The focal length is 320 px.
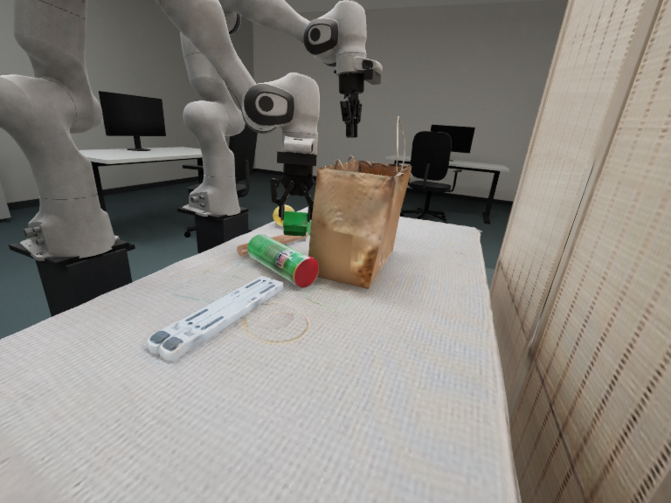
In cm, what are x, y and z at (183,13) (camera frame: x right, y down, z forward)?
(-30.0, -46.9, 63.2)

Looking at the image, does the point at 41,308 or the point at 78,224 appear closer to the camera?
the point at 78,224

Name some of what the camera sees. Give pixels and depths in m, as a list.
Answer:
- brown paper bag (355, 219): 0.684 m
- white folded laptop stand (219, 318): 0.559 m
- green cylinder (304, 265): 0.700 m

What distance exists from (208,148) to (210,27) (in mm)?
488

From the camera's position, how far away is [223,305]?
1.973 ft

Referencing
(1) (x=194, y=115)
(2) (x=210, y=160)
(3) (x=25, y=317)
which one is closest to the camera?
(1) (x=194, y=115)

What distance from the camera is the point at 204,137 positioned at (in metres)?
1.074

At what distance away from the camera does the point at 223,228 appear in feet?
3.876

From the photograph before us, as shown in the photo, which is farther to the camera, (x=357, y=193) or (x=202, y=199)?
(x=202, y=199)

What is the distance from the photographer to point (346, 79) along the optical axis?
3.011 feet

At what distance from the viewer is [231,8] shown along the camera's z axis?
0.977 meters

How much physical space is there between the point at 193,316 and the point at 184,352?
0.258ft

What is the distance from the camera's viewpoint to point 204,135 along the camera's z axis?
1067 mm

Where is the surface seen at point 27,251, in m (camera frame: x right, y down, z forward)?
(-0.739, 0.001, 0.770)

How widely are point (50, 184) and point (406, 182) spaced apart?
85.8cm

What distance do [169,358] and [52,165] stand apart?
0.551m

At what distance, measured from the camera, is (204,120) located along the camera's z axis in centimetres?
102.6

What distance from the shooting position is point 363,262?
2.340 ft
